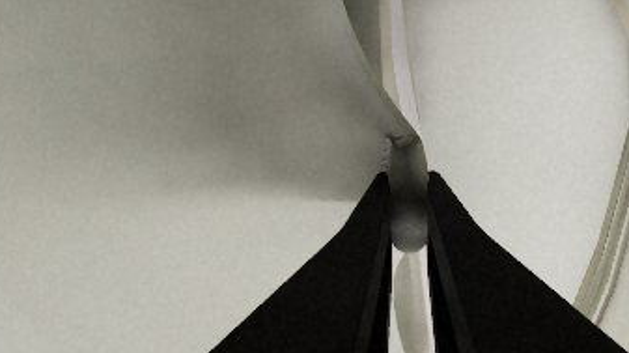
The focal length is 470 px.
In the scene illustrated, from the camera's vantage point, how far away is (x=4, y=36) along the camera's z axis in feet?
0.345

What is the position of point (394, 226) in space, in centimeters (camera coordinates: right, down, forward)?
(2.0, 1.1, 11.0)

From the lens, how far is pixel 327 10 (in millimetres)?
97

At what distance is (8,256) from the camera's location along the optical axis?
6.02 inches

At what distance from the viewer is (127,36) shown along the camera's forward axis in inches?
4.09

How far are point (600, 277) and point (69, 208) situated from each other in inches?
8.78

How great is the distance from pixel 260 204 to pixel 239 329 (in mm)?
72

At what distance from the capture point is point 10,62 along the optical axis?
11.0cm

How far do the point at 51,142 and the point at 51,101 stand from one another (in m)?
0.012

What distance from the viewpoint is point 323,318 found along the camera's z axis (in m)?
0.063

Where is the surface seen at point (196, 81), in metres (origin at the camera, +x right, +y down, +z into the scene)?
(-0.025, -0.022, 0.110)

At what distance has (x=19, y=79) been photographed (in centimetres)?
11.3

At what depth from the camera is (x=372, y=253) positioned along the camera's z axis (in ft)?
0.255

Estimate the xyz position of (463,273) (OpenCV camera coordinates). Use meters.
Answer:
(0.022, 0.014, 0.069)

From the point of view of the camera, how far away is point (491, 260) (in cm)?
7.1
